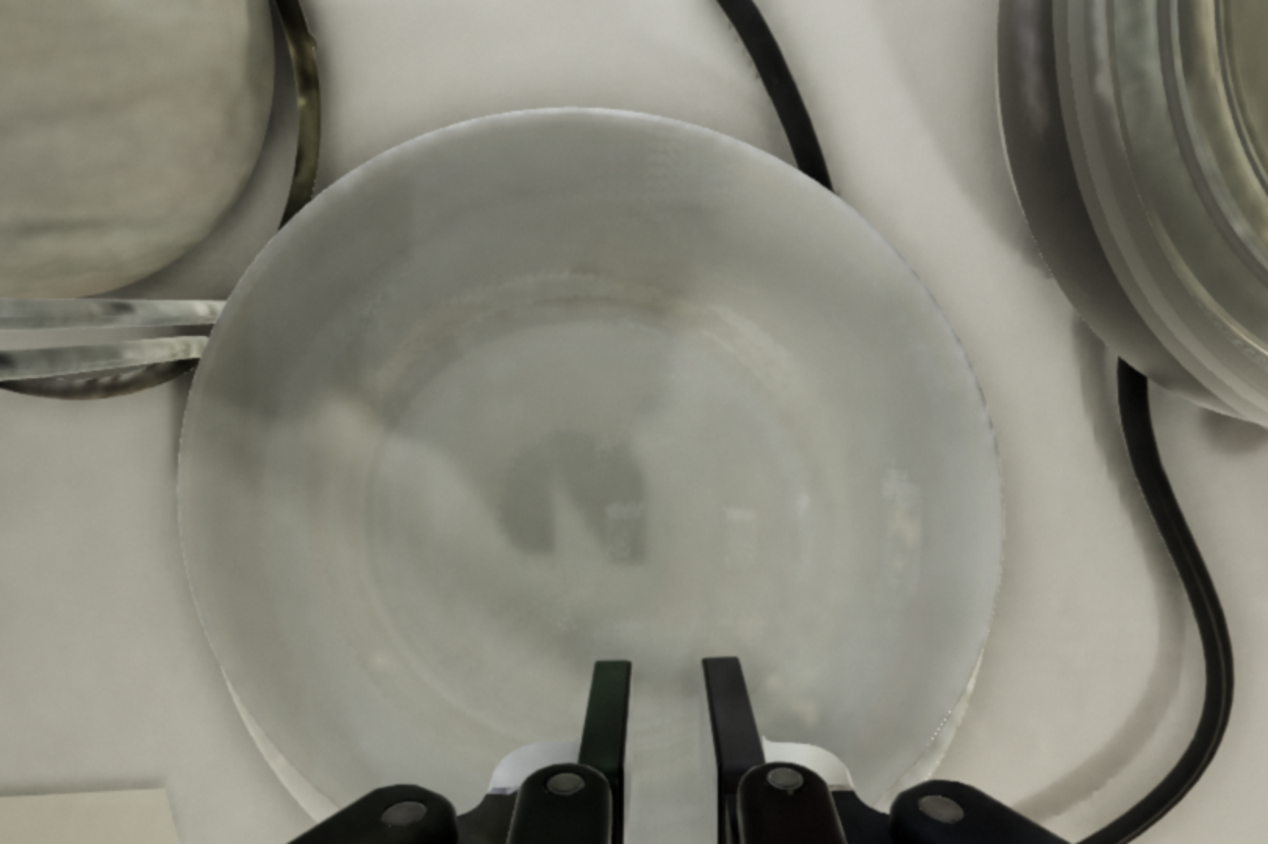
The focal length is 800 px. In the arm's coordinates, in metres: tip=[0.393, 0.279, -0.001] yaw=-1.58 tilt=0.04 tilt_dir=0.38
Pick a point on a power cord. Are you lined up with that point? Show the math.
Power cord: pixel (1142, 818)
Spot straight below the gripper: (666, 634)
Gap right in the image ~ 0.112 m
Gap up in the image ~ -0.045 m
Image right, in the arm's axes = (cos(yaw), sin(yaw)) = (cos(-1.58), sin(-1.58)) = (-0.009, -1.000)
Image up, in the arm's axes = (-sin(yaw), cos(yaw)) = (1.000, -0.009)
Move = gap right * image right + gap up * image up = 0.112 * (-0.009, -1.000) + (-0.045) * (1.000, -0.009) = (-0.046, -0.112) m
Target = tip + move = (0.393, 0.279) + (-0.046, -0.112) = (0.347, 0.167) m
Distance to move = sqrt((-0.046)**2 + (-0.112)**2) = 0.121 m
Lined up (within 0.02 m)? 0.121 >= 0.02, so no
